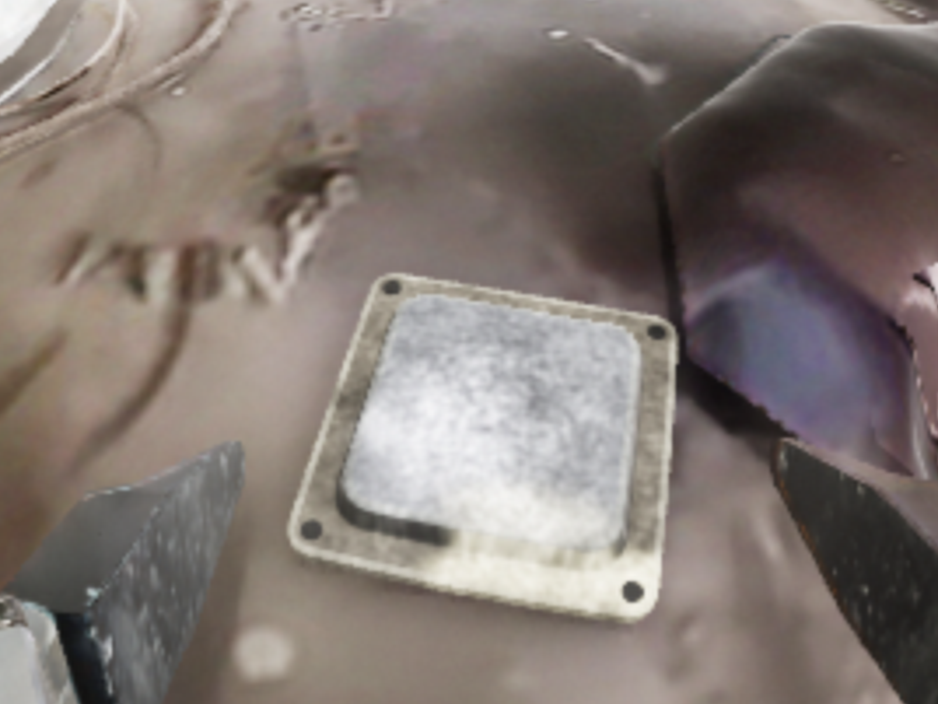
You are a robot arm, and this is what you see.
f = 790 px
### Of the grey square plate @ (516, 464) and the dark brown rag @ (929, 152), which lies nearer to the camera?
The grey square plate

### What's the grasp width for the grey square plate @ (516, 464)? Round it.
6 cm

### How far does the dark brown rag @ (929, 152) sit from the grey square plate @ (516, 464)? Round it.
12 cm

